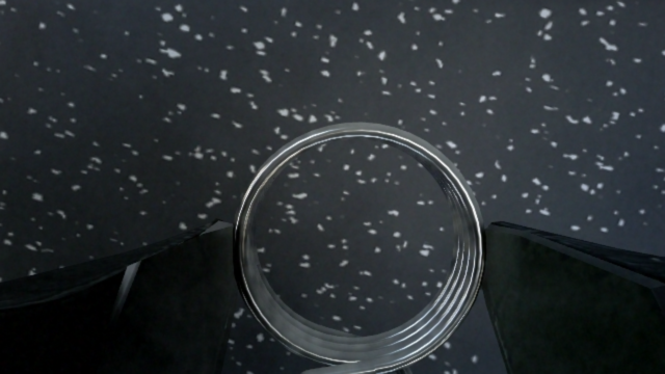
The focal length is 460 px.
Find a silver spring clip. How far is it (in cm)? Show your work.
Position in the image: (467, 258)
Endpoints: (232, 248), (486, 248)
Size in pixels = 486 - 232 = 254 px
Physical size ≈ 5.7 cm
Depth = focal length * physical size / size in pixels = 460 * 5.7 / 254 = 10.3 cm
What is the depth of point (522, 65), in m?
0.255
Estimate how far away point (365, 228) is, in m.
0.265
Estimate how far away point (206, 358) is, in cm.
8.5
